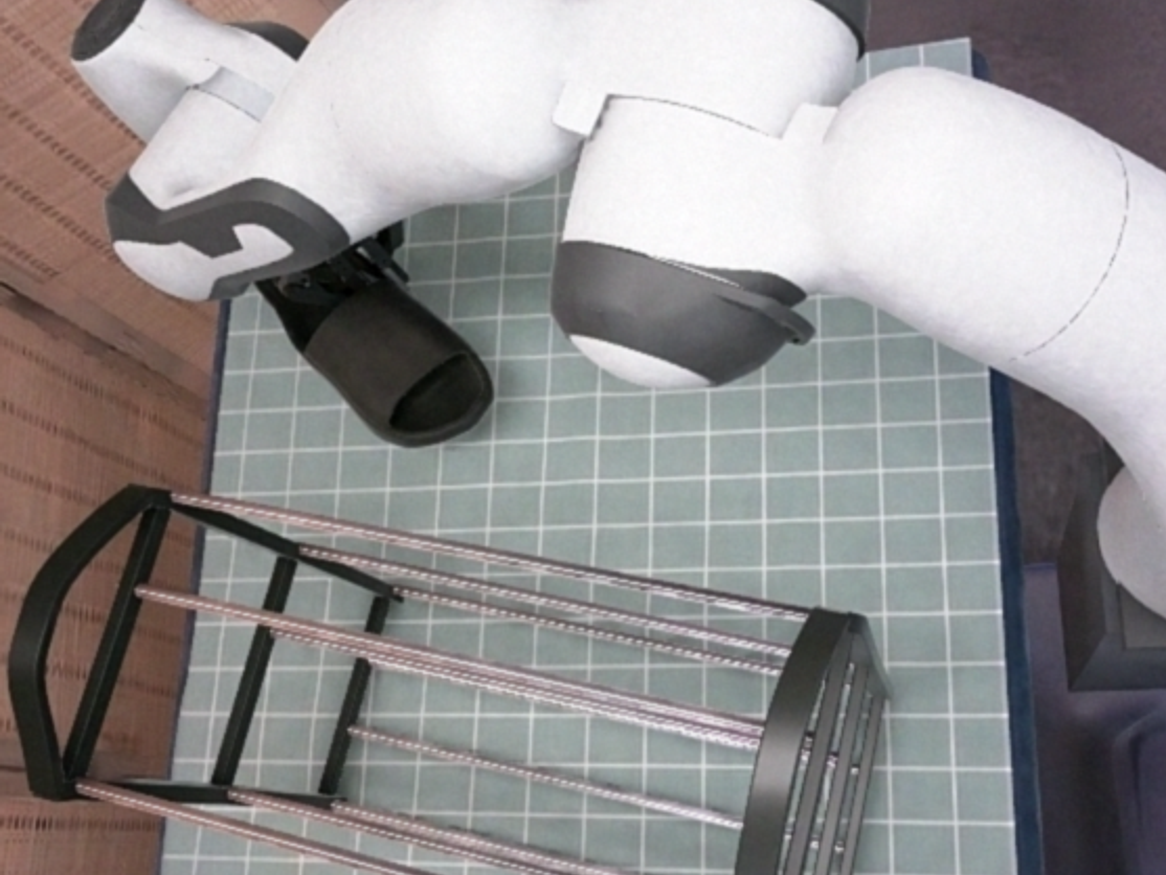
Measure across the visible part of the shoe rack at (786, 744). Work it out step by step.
Real size ~ 50.3 cm
Edges: (10, 642), (866, 798)
Size in the image = sqrt((866 - 10)**2 + (798 - 642)**2) = 870 px
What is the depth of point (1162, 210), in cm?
55.1
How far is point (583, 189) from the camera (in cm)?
57.4
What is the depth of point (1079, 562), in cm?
117.6
